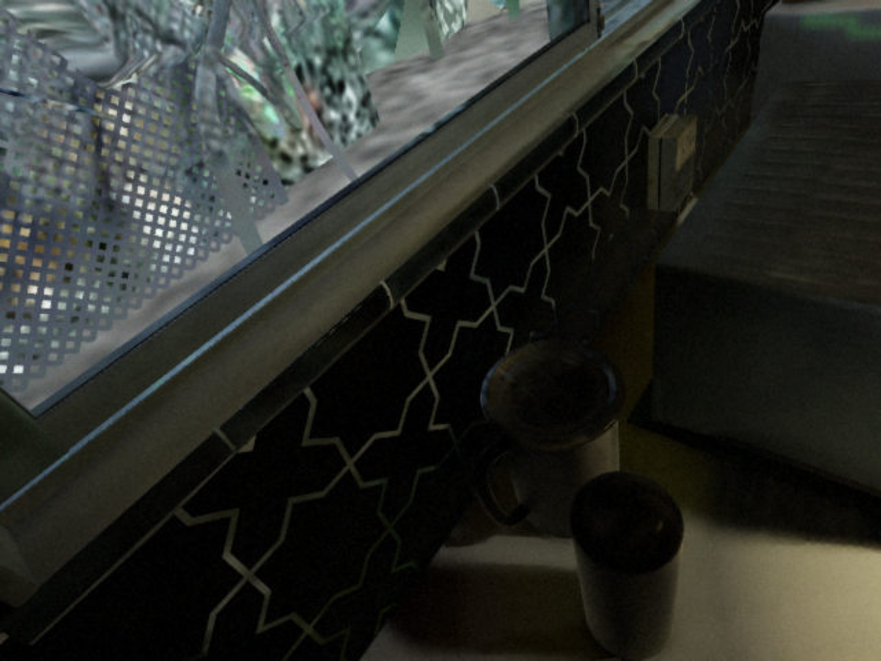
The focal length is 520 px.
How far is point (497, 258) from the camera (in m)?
0.517
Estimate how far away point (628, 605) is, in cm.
38.1
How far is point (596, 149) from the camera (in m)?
0.619
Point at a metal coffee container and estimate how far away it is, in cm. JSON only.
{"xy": [591, 389], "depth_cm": 47.2}
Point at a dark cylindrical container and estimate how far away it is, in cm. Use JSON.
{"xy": [640, 566], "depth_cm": 34.3}
